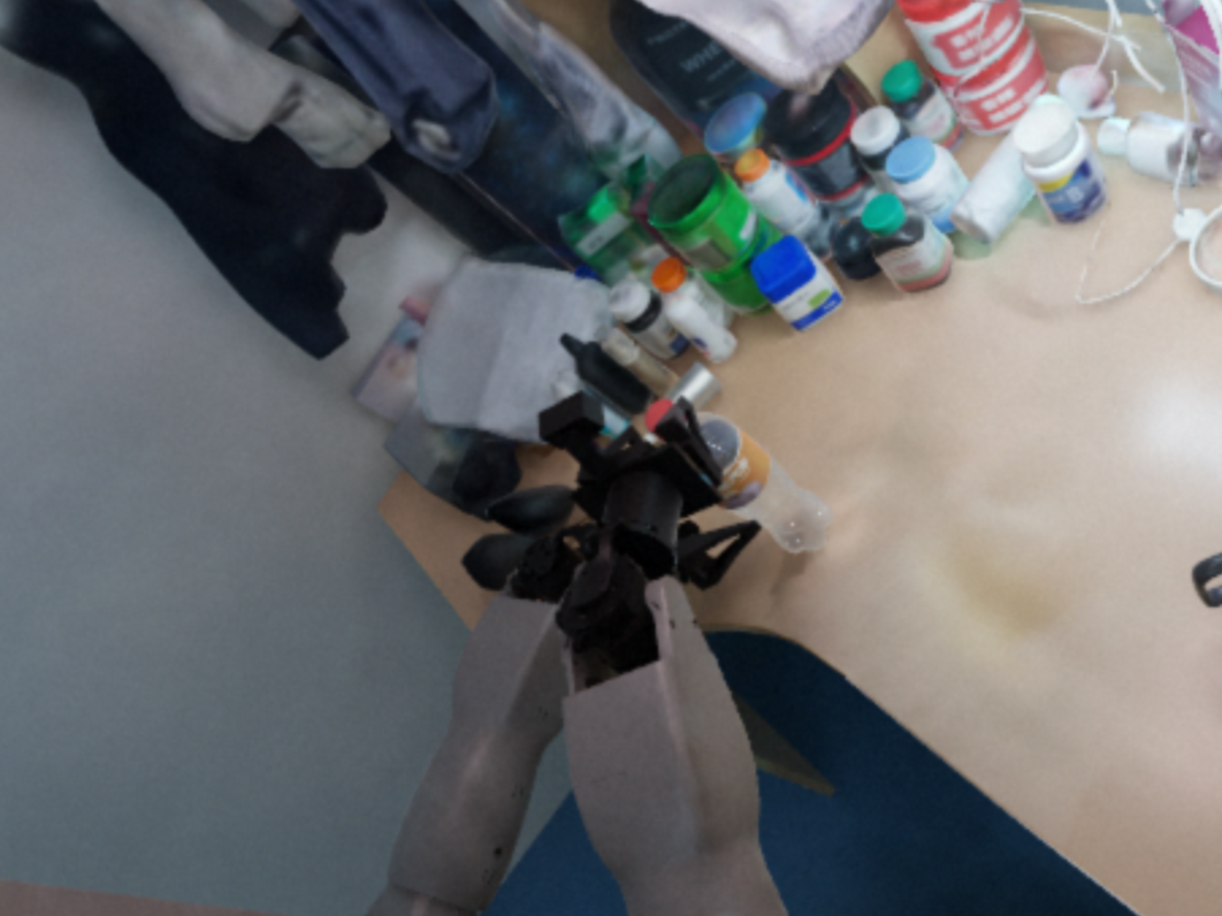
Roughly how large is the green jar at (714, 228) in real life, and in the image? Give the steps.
Real span ≈ 12.6 cm
Endpoints: (666, 172), (742, 260)
Apparent span = √((742 - 666)² + (260 - 172)²) = 116 px
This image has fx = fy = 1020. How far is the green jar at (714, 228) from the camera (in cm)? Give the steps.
Distance from the camera = focal length × real span / apparent span = 1020 × 12.6 / 116 = 110.8 cm
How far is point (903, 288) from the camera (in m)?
1.075
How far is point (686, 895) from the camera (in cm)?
61.2
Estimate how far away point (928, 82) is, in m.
1.078
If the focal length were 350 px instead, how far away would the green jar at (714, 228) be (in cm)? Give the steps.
Distance from the camera = focal length × real span / apparent span = 350 × 12.6 / 116 = 38.0 cm
